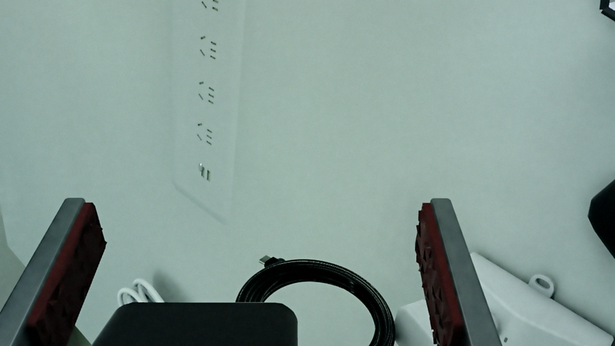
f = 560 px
### In this picture, how far from the camera is point 165,6? Reply in plain English.
From the viewpoint of this photo, point 165,6 is 51.5 centimeters away.

### In this picture, how far from the camera is point 313,190? Reply in plain English.
From the viewpoint of this photo, point 313,190 is 45.3 centimeters away.

### In this picture, how far from the camera is point 319,122? Reply in plain English.
From the viewpoint of this photo, point 319,122 is 42.6 centimeters away.

### In this picture, how far from the camera is point 152,113? Reply in plain English.
From the viewpoint of this photo, point 152,113 is 58.8 centimeters away.

